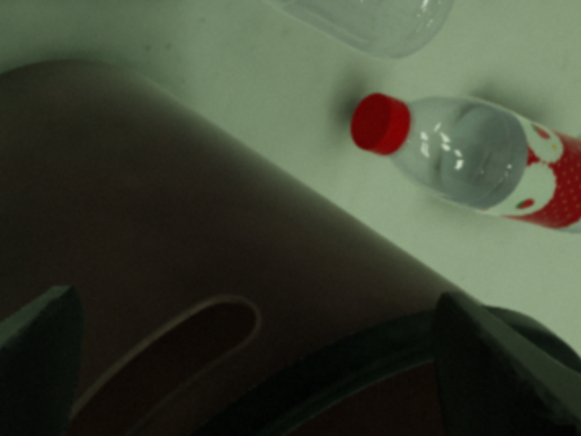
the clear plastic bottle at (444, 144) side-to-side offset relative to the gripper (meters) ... 0.10 to the right
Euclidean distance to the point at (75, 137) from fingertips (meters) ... 0.18
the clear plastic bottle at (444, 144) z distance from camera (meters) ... 0.46
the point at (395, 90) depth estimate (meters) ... 0.49
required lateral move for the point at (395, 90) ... right
